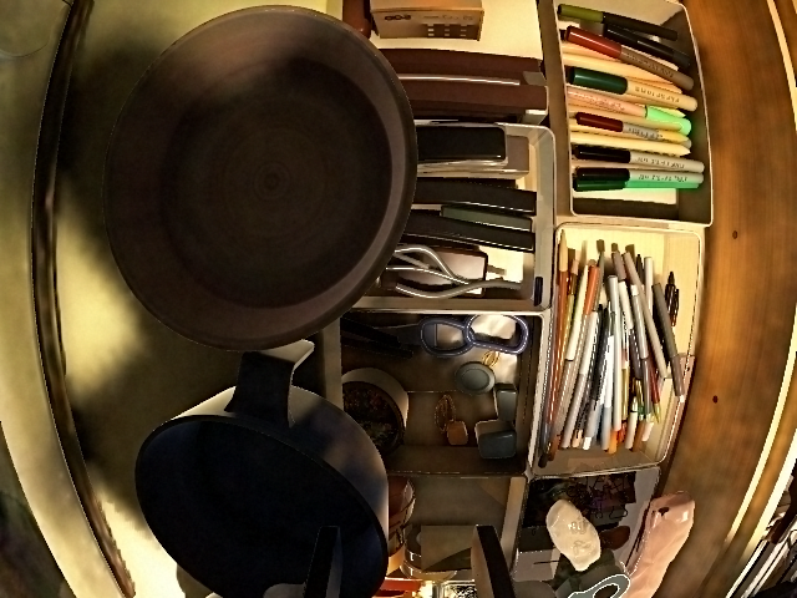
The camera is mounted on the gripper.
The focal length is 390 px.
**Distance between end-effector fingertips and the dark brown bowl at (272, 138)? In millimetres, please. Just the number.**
163

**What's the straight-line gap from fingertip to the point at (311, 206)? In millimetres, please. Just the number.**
131

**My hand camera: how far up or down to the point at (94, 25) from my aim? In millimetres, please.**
up 243

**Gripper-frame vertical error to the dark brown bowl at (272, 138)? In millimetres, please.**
up 146

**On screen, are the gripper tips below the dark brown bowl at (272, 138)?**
yes

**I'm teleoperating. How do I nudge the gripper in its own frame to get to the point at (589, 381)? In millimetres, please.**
right 171, down 24 and forward 199

